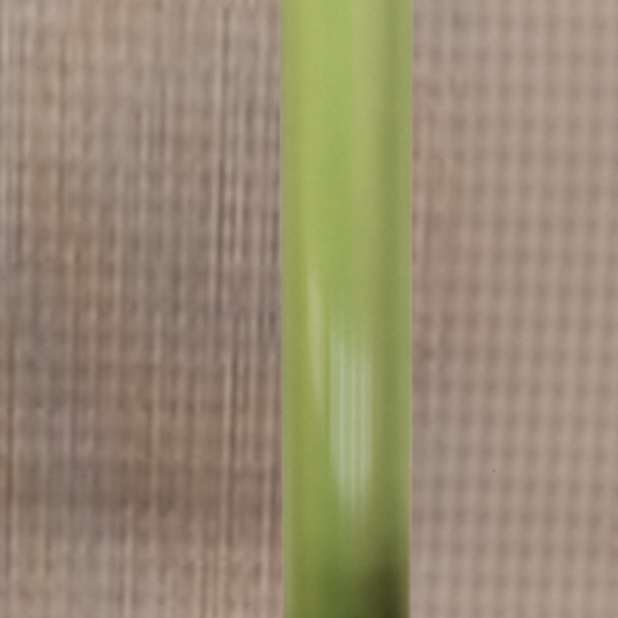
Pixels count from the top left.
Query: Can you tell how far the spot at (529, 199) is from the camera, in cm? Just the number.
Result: 22.2
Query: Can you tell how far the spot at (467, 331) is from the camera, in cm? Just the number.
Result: 22.5
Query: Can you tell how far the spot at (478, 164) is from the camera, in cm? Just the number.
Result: 22.3
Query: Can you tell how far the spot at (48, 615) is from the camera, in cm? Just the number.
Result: 23.9
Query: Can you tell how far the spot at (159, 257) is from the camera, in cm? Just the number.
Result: 23.3
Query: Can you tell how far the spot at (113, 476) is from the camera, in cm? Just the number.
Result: 23.6
